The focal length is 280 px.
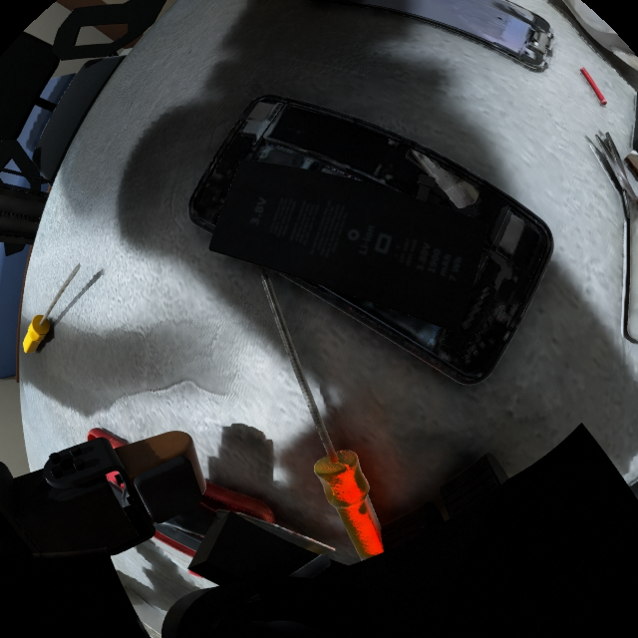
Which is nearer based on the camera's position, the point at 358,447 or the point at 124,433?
the point at 358,447

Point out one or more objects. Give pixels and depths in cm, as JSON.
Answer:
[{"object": "black phone battery", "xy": [315, 230], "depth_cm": 9.0}, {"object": "yellow handled screwdriver", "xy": [34, 340], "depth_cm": 14.4}]

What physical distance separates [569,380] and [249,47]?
0.22 m

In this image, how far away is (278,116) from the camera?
9.5 centimetres

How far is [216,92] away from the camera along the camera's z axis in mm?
108

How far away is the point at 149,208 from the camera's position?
0.395ft

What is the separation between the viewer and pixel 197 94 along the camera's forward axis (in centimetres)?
11.1

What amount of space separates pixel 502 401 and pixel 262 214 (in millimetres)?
112

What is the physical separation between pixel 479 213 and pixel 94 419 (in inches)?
9.57

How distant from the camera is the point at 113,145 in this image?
5.03 inches

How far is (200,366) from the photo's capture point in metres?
0.12

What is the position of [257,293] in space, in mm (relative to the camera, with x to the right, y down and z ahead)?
(-24, -10, 109)

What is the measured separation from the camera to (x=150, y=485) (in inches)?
2.62

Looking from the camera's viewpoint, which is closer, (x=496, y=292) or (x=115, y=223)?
(x=496, y=292)

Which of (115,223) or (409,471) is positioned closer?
(409,471)

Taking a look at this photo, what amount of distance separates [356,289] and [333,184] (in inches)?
1.43

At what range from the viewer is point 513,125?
79mm

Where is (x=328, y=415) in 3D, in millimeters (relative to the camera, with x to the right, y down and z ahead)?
(4, 37, 105)
